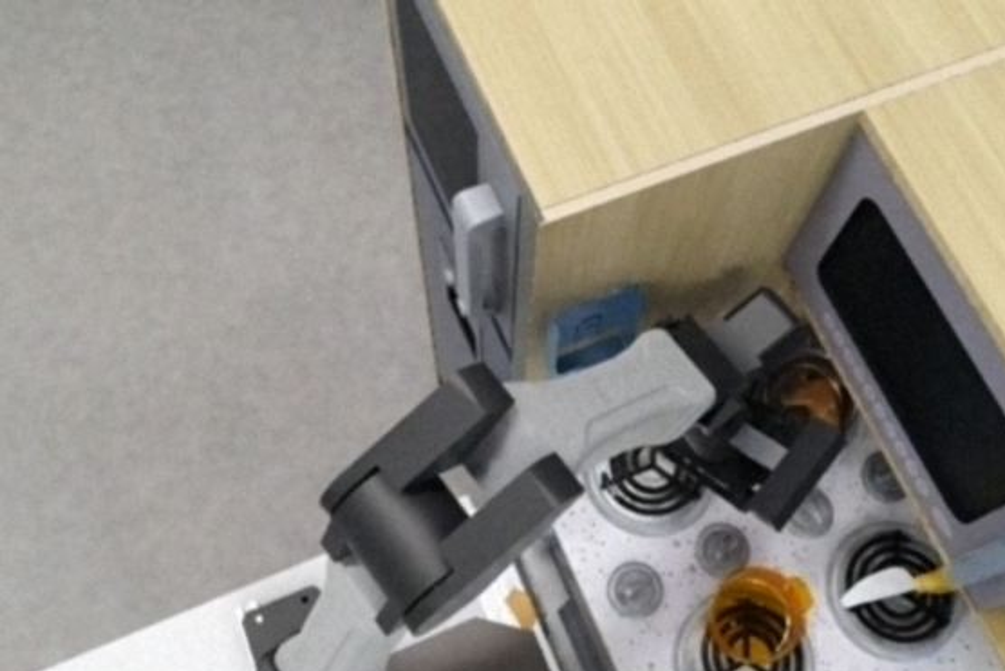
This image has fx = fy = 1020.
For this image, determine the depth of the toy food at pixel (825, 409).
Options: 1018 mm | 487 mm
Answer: 1018 mm
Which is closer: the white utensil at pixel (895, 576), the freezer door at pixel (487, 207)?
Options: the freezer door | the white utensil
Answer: the freezer door
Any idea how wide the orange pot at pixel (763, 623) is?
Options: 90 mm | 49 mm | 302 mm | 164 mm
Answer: 90 mm
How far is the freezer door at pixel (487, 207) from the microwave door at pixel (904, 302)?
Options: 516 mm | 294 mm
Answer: 294 mm
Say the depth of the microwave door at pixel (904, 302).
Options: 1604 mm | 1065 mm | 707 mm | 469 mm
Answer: 707 mm
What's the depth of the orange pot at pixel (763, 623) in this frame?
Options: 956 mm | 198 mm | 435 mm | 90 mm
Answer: 956 mm
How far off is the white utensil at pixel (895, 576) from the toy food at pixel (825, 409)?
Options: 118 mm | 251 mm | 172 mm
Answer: 172 mm
